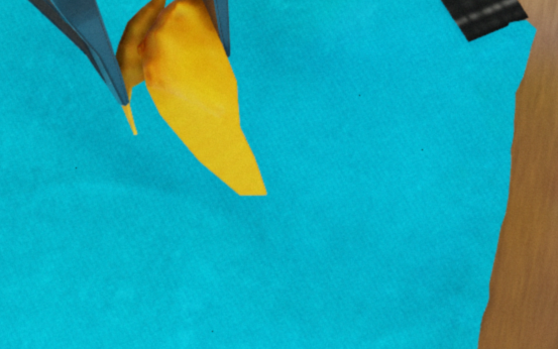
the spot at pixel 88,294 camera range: 1.19 metres
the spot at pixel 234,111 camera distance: 1.14 metres
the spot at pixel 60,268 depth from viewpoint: 1.20 metres
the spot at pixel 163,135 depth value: 1.23 metres
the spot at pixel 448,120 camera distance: 1.24 metres
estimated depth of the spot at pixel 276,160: 1.23 metres
